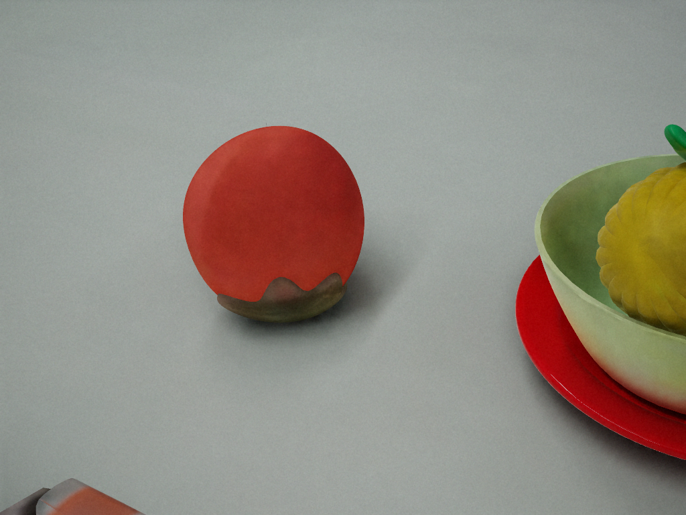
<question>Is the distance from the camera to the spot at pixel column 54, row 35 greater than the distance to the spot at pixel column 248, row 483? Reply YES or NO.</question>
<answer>YES.</answer>
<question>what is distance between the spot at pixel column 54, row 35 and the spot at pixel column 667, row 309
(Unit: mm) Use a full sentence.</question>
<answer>The direct distance between the spot at pixel column 54, row 35 and the spot at pixel column 667, row 309 works out to 452 mm.</answer>
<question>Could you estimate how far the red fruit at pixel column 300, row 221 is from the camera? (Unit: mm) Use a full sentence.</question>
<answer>The image puts the red fruit at pixel column 300, row 221 at a depth of 209 mm.</answer>
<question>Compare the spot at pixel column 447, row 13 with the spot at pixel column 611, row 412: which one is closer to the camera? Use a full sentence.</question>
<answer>Comparing how far the spot at pixel column 447, row 13 and the spot at pixel column 611, row 412 are from the camera, the nearer is the spot at pixel column 611, row 412.</answer>
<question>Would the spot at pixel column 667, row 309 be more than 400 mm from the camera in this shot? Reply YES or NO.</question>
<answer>NO.</answer>
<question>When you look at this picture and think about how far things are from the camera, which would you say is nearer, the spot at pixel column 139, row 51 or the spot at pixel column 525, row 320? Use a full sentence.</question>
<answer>The spot at pixel column 139, row 51 and the spot at pixel column 525, row 320 differ in depth, and the closer of them is the spot at pixel column 525, row 320.</answer>
